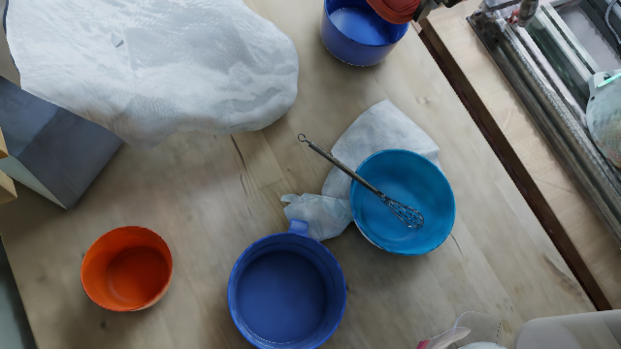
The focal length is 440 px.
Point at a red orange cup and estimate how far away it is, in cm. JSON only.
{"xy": [130, 264], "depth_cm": 41.8}
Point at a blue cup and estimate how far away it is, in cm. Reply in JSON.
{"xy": [301, 308], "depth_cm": 43.1}
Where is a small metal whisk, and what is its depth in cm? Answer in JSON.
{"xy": [326, 156], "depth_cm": 43.1}
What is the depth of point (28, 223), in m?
0.416
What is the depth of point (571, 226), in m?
0.590
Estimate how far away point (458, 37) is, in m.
0.670
